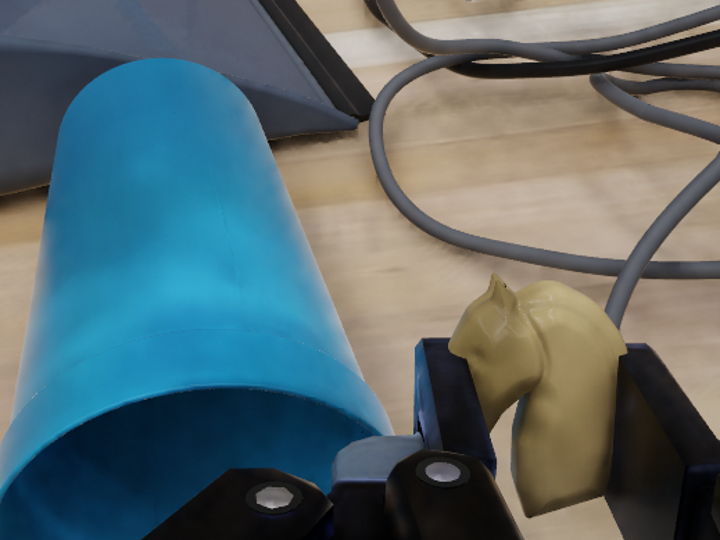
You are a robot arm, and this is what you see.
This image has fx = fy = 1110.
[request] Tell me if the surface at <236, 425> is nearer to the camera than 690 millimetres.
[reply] yes
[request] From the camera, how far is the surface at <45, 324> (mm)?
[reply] 235 millimetres
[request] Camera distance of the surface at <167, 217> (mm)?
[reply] 247 millimetres
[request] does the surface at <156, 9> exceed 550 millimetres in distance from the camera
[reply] no
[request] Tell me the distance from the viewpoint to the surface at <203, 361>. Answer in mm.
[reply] 203 millimetres
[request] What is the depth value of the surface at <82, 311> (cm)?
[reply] 22.6 centimetres
